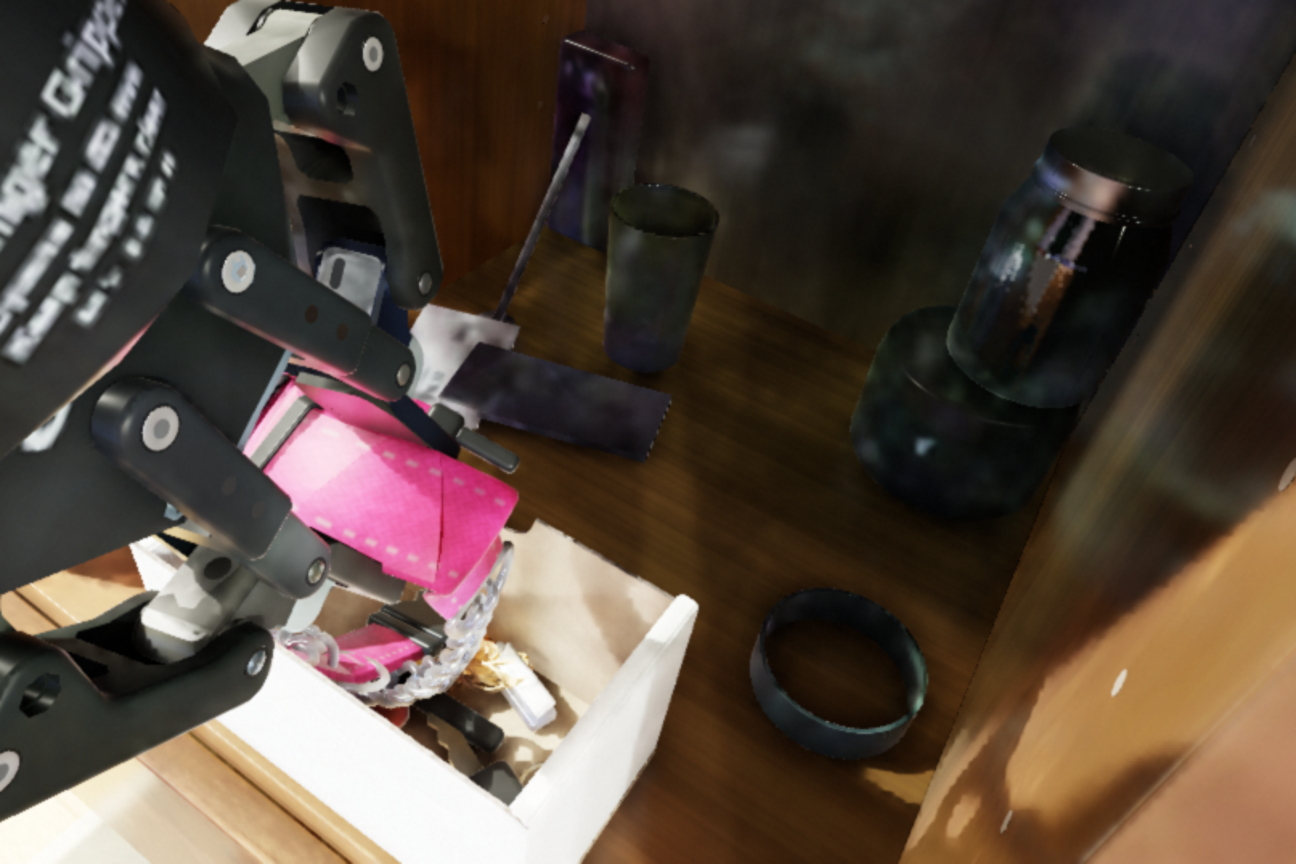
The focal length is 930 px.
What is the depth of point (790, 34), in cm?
47.4
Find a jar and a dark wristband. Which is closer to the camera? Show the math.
Jar: at (1054, 296), depth ≈ 37.1 cm
Dark wristband: at (818, 733), depth ≈ 32.9 cm
Comparison: 32.9 < 37.1
Closer: dark wristband
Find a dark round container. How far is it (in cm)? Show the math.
Pixel: (986, 444)
Endpoints: (872, 360), (1037, 490)
Apparent size = √((1037 − 872)² + (490 − 360)²) = 210 px
True size ≈ 9.6 cm
Depth = focal length × true size / apparent size = 930 × 9.6 / 210 = 42.5 cm
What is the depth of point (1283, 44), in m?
0.369
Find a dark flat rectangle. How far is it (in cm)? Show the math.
Pixel: (567, 397)
Endpoints: (454, 373), (658, 429)
Apparent size = √((658 − 454)² + (429 − 373)²) = 212 px
True size ≈ 10.5 cm
Depth = focal length × true size / apparent size = 930 × 10.5 / 212 = 46.1 cm
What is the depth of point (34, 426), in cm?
9.4
